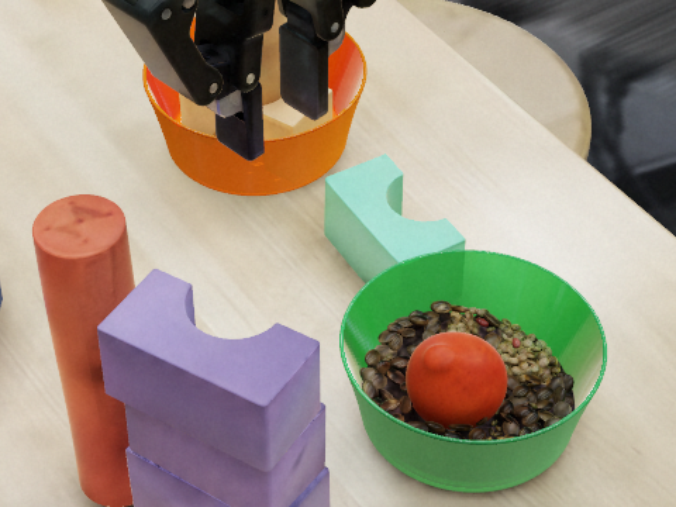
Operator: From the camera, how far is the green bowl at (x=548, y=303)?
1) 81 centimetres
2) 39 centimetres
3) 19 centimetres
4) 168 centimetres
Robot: 1) 81 centimetres
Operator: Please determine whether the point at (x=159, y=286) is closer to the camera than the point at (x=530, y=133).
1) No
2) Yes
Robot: 2) Yes
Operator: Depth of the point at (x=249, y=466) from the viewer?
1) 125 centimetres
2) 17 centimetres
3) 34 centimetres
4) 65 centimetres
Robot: 4) 65 centimetres
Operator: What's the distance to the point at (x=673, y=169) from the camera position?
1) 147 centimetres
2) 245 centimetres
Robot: 2) 245 centimetres
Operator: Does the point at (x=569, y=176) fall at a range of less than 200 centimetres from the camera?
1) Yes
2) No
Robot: 1) Yes
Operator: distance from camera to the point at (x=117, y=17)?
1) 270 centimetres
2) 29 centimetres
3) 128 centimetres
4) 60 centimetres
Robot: 4) 60 centimetres
